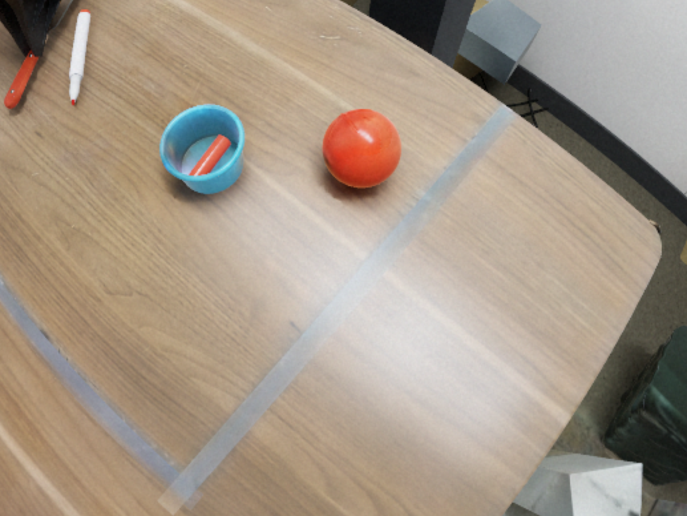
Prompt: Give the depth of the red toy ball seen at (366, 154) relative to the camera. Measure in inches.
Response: Looks like 14.6 inches.

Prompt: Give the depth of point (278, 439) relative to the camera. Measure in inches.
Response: Looks like 14.4 inches.

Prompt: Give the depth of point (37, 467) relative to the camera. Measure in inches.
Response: Looks like 13.8 inches.

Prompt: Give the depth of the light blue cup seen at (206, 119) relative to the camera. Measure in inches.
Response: Looks like 16.3 inches.

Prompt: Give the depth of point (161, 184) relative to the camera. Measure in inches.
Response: Looks like 16.8 inches.

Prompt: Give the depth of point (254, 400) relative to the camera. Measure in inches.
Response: Looks like 14.8 inches.

